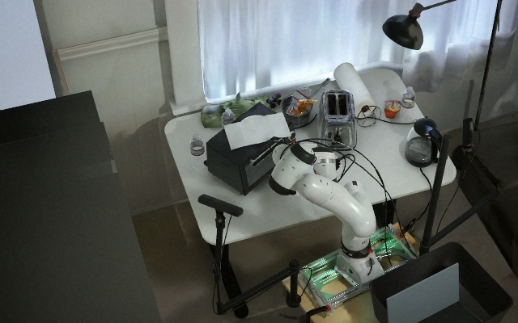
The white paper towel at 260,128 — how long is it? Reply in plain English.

The overall length of the white paper towel at 260,128 works out to 27 centimeters.

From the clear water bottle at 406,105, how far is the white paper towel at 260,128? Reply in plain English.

The segment joining the clear water bottle at 406,105 and the white paper towel at 260,128 has a length of 73 centimeters.

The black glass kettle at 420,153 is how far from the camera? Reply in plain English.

The distance from the camera to the black glass kettle at 420,153 comes out to 440 centimeters.

